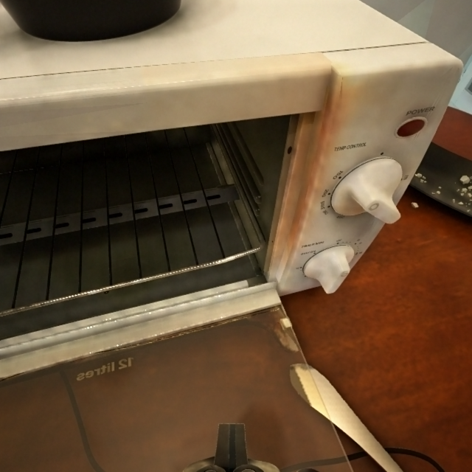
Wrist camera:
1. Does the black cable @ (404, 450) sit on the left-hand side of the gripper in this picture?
No.
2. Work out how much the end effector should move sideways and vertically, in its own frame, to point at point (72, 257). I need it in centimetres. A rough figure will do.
Left by 14 cm, up by 10 cm.
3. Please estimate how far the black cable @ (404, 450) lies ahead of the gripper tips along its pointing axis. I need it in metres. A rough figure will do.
0.07 m.
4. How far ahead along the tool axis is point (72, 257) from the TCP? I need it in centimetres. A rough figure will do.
11 cm.
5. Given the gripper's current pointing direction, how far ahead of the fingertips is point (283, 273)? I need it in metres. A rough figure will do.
0.07 m.
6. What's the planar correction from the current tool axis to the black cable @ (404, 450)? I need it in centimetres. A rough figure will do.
Right by 12 cm, down by 4 cm.
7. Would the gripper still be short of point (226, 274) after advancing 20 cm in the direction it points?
No.
